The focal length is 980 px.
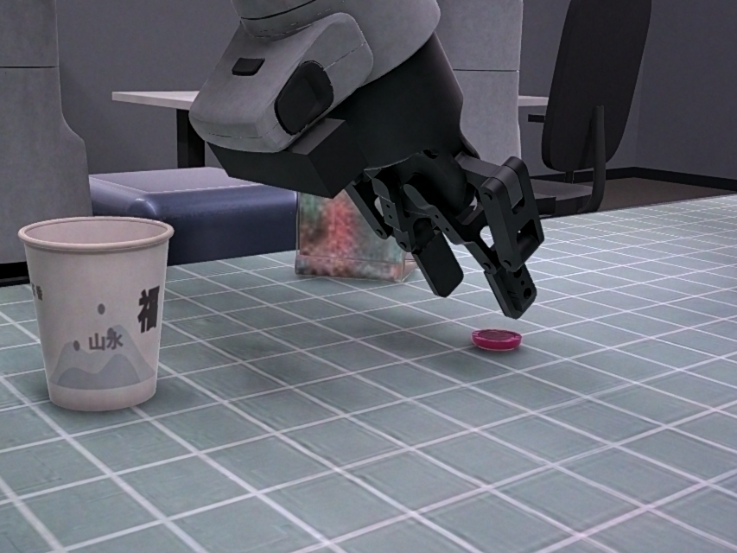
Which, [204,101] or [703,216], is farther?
[703,216]

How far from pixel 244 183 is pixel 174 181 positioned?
0.248ft

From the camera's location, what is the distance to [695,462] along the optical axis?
1.376ft

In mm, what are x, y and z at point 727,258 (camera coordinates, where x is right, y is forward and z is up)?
(310, 845, 15)

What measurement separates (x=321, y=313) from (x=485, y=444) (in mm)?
228

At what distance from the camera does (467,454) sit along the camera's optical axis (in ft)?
1.383

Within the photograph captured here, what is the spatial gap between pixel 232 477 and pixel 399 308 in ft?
0.916

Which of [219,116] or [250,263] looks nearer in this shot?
[219,116]

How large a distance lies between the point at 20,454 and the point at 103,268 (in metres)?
0.088

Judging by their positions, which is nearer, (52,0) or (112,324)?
(112,324)

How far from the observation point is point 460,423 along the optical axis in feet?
1.497

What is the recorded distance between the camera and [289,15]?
1.415 feet

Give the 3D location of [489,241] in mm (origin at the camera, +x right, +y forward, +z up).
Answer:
(111, 896, 32)

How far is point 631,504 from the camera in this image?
37.9cm

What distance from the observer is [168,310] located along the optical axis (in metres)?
0.637

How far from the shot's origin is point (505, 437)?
441mm

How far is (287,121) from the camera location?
42.8 centimetres
